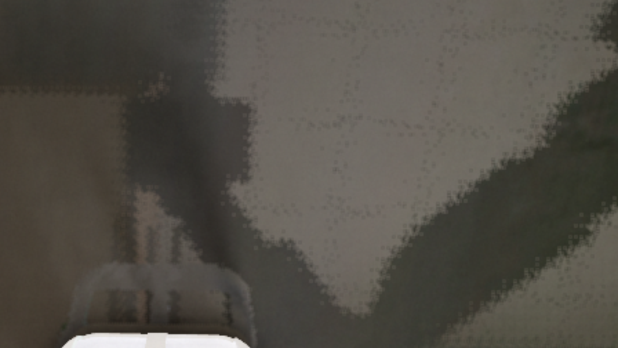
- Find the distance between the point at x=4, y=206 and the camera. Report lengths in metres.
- It's roughly 0.196 metres from the lens.
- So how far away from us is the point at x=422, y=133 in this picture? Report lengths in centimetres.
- Approximately 22.6 centimetres.
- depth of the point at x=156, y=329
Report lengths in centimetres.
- About 22.1 centimetres.
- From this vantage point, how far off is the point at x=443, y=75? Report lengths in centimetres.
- The depth is 22.2 centimetres.
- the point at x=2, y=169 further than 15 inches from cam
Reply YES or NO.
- NO.
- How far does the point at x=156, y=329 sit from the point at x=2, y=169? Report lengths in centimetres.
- About 9.2 centimetres, straight-line.
